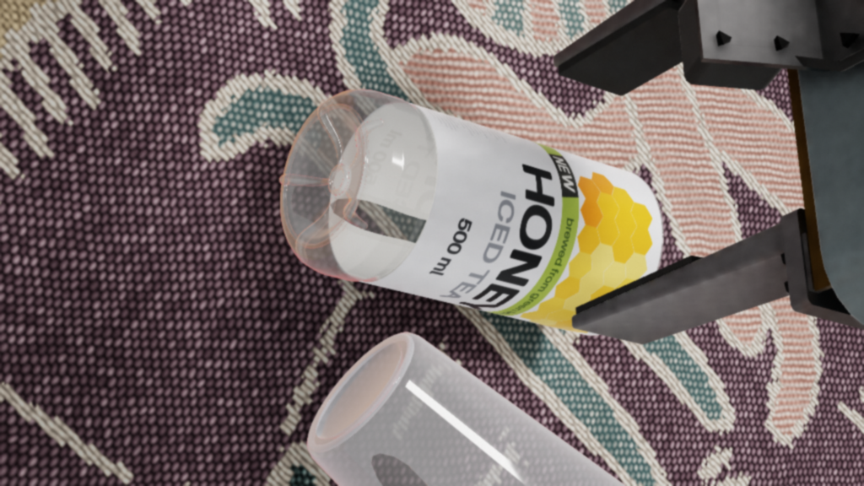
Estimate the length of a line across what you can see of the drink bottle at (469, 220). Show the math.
Physical span ≈ 5.6 cm
Edge pixels: (444, 301), (498, 130)
Span in pixels = sqrt((498 - 444)^2 + (301 - 130)^2) = 179 px
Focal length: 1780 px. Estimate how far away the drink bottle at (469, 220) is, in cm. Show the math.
Distance from the camera = focal length * physical span / span in pixels = 1780 * 5.6 / 179 = 55.7 cm
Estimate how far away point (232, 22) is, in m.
0.564
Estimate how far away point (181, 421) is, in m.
0.527
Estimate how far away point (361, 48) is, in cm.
59.6
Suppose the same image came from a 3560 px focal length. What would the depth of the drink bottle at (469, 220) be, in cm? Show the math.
Distance from the camera = focal length * physical span / span in pixels = 3560 * 5.6 / 179 = 111.4 cm
